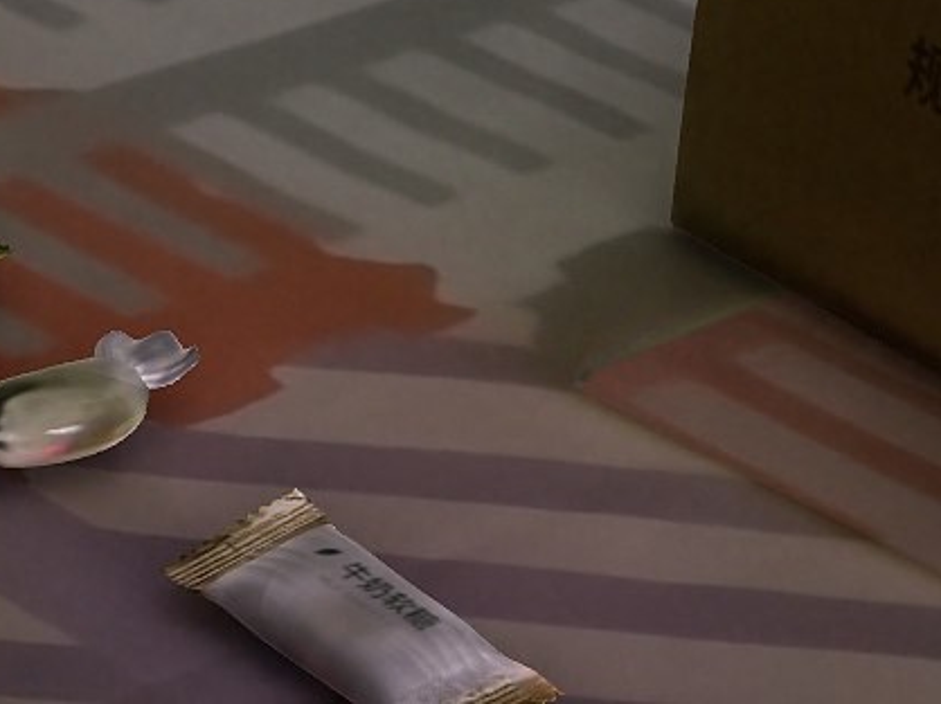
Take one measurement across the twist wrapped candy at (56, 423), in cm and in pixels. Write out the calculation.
Real size ≈ 1.5 cm
Opposite edges: (32, 371), (72, 458)
Size in the image = √((72 - 32)² + (458 - 371)²) = 96 px
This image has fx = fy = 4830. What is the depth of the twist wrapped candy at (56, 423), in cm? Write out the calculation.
Distance from the camera = focal length × real size / size in the image = 4830 × 1.5 / 96 = 75.5 cm
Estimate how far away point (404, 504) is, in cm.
71.2
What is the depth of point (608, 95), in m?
0.859
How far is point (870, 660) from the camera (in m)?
0.685
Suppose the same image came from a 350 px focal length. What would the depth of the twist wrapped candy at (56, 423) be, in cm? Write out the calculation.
Distance from the camera = focal length × real size / size in the image = 350 × 1.5 / 96 = 5.5 cm
